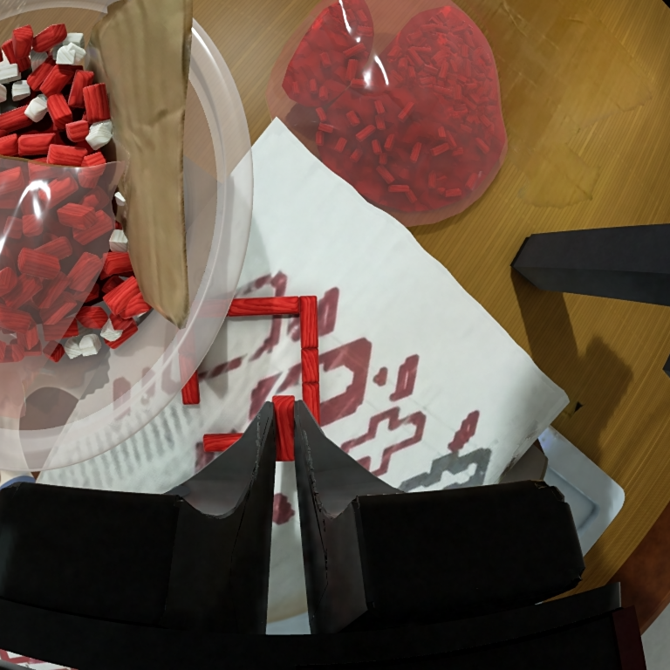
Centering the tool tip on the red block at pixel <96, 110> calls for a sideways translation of 7.2 cm left.
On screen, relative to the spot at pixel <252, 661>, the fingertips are higher.
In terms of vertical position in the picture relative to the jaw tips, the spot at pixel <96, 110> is further up.
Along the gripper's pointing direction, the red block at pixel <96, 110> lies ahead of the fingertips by 8.4 cm.
